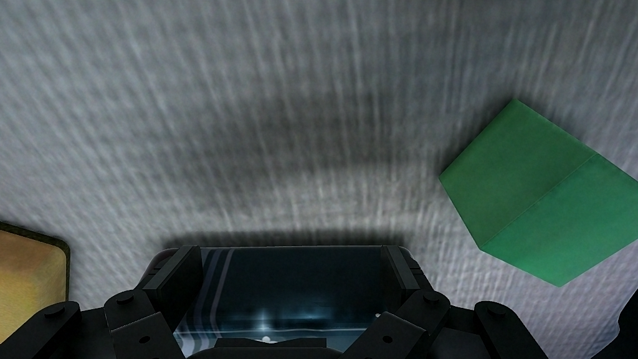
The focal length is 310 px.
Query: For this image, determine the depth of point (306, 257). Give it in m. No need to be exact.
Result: 0.18
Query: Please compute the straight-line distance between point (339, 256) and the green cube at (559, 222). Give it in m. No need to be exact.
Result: 0.10
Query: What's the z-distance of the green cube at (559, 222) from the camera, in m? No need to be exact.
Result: 0.11
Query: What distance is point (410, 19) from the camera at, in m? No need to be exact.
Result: 0.12
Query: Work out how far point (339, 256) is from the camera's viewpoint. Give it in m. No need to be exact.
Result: 0.18
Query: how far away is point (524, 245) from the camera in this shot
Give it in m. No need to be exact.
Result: 0.12
